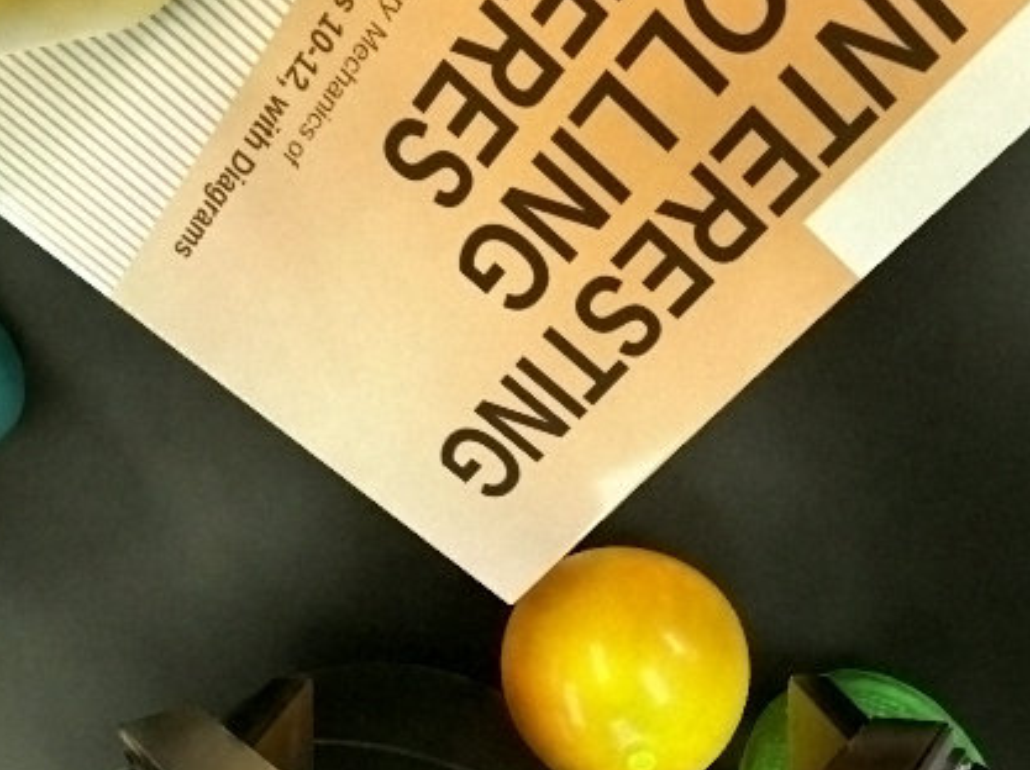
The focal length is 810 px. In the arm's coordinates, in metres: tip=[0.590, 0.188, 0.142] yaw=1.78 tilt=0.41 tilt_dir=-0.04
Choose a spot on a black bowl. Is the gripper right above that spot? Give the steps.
Black bowl: at (475, 714)
Where the gripper would land: (569, 550)
Offset right in the picture: about -0.028 m
Offset up in the picture: about -0.058 m
Picture right, in the arm's axes = (cos(yaw), sin(yaw)) = (cos(1.78), sin(1.78)) = (-0.208, 0.978)
Picture up, in the arm's axes = (-sin(yaw), cos(yaw)) = (-0.978, -0.208)
Move = offset right * picture right + offset up * picture up = -0.028 * (-0.208, 0.978) + (-0.058) * (-0.978, -0.208) = (0.063, -0.015) m
Goal = tip + move = (0.590, 0.188) + (0.063, -0.015) = (0.653, 0.173) m
Length of the move = sqrt(0.063^2 + (-0.015)^2) = 0.065 m
Lined up (within 0.02 m)? 0.065 >= 0.02, so no
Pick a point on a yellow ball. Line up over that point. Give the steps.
Yellow ball: at (628, 672)
Where the gripper would land: (569, 550)
Offset right in the picture: about 0.017 m
Offset up in the picture: about -0.028 m
Picture right, in the arm's axes = (cos(yaw), sin(yaw)) = (cos(1.78), sin(1.78)) = (-0.208, 0.978)
Picture up, in the arm's axes = (-sin(yaw), cos(yaw)) = (-0.978, -0.208)
Move = offset right * picture right + offset up * picture up = 0.017 * (-0.208, 0.978) + (-0.028) * (-0.978, -0.208) = (0.024, 0.022) m
Goal = tip + move = (0.590, 0.188) + (0.024, 0.022) = (0.614, 0.210) m
Length of the move = sqrt(0.024^2 + 0.022^2) = 0.033 m
Lined up before the move (within 0.02 m)? 0.033 >= 0.02, so no
